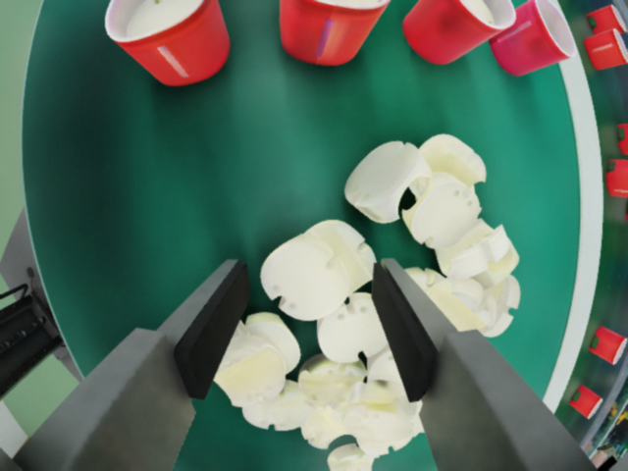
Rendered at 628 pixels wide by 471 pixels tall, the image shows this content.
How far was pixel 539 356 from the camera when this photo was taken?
0.126m

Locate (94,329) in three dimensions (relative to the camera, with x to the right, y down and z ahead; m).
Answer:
(-0.096, 0.041, 0.086)

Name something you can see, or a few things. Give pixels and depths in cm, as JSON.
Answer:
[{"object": "loose white insert", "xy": [313, 292], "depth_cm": 8.4}, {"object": "red case", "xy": [306, 28], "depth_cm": 6.0}, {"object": "belt rail", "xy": [589, 243], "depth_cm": 11.5}]

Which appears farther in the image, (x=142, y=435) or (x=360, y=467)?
(x=360, y=467)

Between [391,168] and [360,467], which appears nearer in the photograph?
[391,168]

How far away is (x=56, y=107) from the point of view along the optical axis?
69mm

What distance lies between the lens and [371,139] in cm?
8.9

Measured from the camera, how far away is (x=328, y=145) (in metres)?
0.088

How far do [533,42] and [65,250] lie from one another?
8.38 inches

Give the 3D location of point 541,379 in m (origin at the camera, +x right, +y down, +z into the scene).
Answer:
(0.171, 0.108, 0.132)

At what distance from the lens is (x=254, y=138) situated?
0.084 meters

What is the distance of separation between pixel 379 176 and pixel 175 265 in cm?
7.5

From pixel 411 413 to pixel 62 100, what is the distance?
190mm

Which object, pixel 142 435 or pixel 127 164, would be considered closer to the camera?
pixel 142 435

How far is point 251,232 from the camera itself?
8.9 cm

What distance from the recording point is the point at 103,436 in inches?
0.72

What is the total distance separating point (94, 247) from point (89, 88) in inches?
2.54

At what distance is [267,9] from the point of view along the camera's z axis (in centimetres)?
7.6
